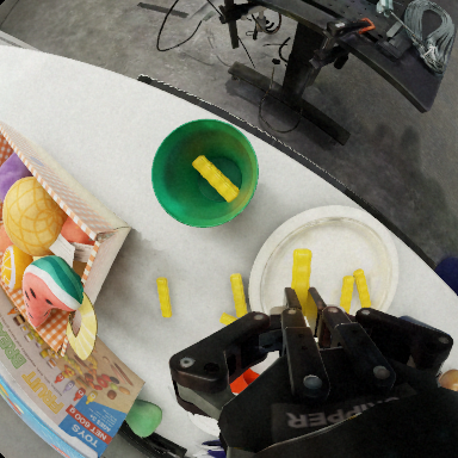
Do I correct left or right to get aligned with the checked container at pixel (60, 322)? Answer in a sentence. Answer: In the photo, the checked container at pixel (60, 322) is found to the left of the gripper.
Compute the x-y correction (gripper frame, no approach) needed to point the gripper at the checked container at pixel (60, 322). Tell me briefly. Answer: Go 10.7 inches to the left and 2.8 inches down.
